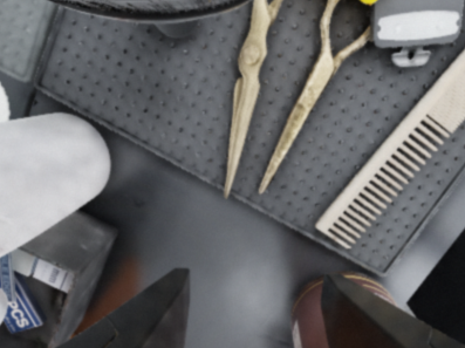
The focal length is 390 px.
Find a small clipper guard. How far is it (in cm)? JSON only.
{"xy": [414, 18], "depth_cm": 20.2}
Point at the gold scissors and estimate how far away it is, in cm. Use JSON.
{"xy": [301, 113], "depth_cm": 22.5}
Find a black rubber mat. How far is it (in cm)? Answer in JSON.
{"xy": [357, 97], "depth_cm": 22.8}
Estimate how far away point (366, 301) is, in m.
0.087
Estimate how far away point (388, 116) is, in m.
0.228
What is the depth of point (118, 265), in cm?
28.0
